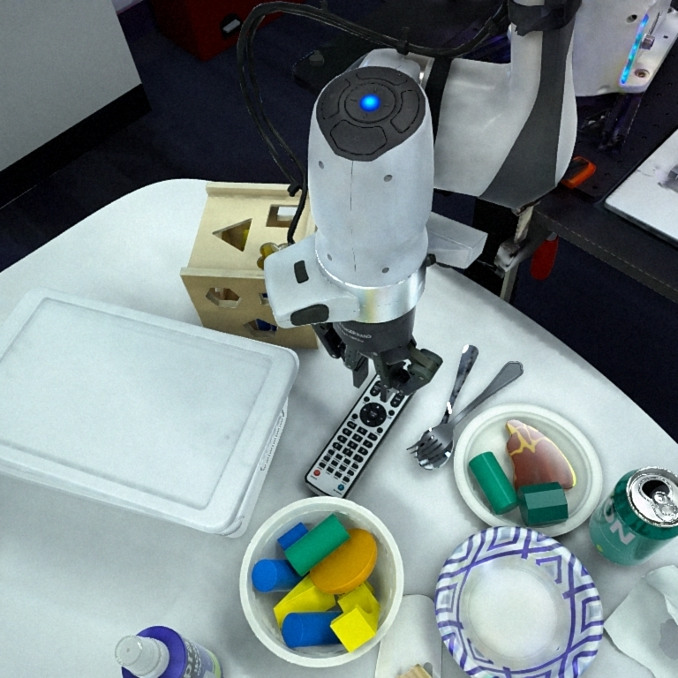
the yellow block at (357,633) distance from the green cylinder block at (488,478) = 8.3 inches
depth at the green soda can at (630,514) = 22.7 inches
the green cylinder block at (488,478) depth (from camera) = 27.2 inches
